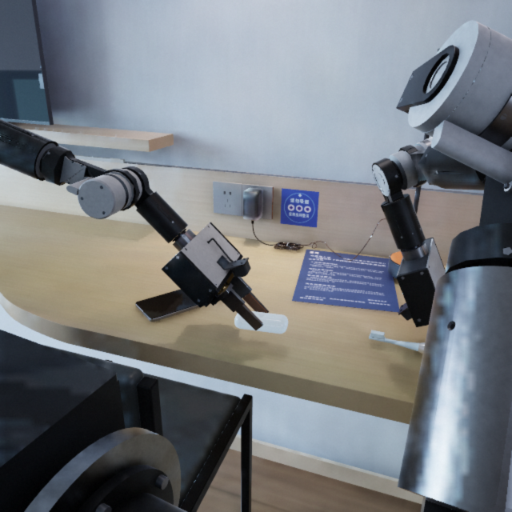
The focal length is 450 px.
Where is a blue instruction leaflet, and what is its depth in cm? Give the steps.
Position in the image: (363, 290)
Endpoints: (299, 275), (395, 285)
Span in pixels = √((395 − 299)² + (285 − 275)²) = 97 px
Physical span ≈ 20.8 cm
Distance = focal length × physical span ÷ span in pixels = 450 × 20.8 ÷ 97 = 96.5 cm
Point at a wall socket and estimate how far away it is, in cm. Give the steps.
Position in the image: (219, 196)
Endpoints: (240, 215), (243, 184)
Span in pixels = √((243 − 240)² + (215 − 184)²) = 31 px
Physical span ≈ 8.7 cm
Distance = focal length × physical span ÷ span in pixels = 450 × 8.7 ÷ 31 = 126.3 cm
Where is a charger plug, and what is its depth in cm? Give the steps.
Position in the image: (256, 202)
Endpoints: (253, 188), (253, 223)
Span in pixels = 223 − 188 = 35 px
Physical span ≈ 9.3 cm
Distance = focal length × physical span ÷ span in pixels = 450 × 9.3 ÷ 35 = 119.6 cm
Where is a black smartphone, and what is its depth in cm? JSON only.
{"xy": [160, 306], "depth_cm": 86.2}
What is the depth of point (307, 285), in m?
0.970
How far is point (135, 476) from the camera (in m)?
0.339
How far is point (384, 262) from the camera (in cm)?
109.2
